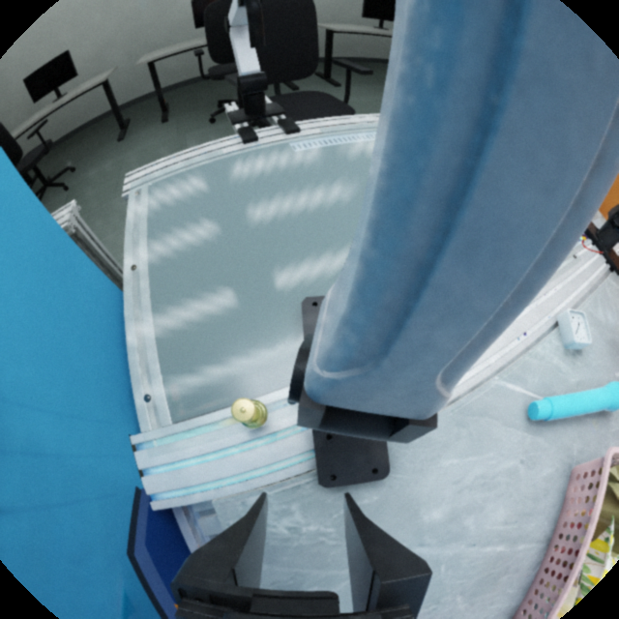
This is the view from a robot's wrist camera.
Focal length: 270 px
The pink plastic basket at (574,473) sits 19.7 cm from the camera.
Given the white square clock at (577,339) and the small brass knob at (242,408), the farther one from the lens is the white square clock.
As the crow flies, the pink plastic basket at (574,473) to the small brass knob at (242,408) is 43.8 cm.
The camera's distance to the spot at pixel (380,307) comes out to 6.2 cm.
The estimated depth of the spot at pixel (243,537) from the camera is 9.0 cm.
In camera coordinates, the blue toy microphone at (566,408) has a depth of 22.0 cm.
